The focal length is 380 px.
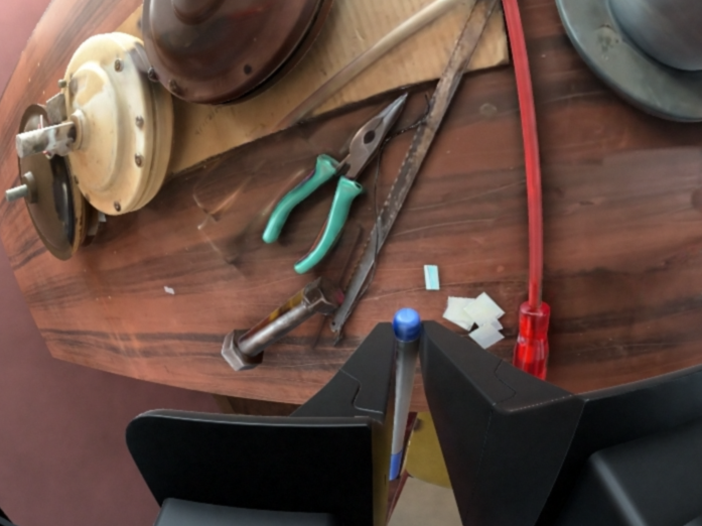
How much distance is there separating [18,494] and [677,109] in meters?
1.780

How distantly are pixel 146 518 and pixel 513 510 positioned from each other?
1876 millimetres

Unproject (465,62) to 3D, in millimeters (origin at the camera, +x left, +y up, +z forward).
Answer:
(-69, 120, 201)

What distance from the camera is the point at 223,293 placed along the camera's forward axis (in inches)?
14.72

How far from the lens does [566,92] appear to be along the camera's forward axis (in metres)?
0.187

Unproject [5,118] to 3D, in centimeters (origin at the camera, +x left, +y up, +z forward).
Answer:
(68.5, 28.2, 49.9)

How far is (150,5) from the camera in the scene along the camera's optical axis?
9.05 inches

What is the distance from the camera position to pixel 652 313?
0.689 feet

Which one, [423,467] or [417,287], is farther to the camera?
[423,467]

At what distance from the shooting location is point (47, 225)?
40.1 cm

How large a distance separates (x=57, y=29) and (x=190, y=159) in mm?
342

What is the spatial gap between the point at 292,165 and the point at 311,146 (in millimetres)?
23

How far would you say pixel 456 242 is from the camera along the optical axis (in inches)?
10.02

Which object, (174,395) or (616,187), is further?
(174,395)

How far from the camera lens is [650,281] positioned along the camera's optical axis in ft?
0.669

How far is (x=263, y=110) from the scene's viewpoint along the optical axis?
10.57 inches

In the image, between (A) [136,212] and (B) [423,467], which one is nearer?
(A) [136,212]
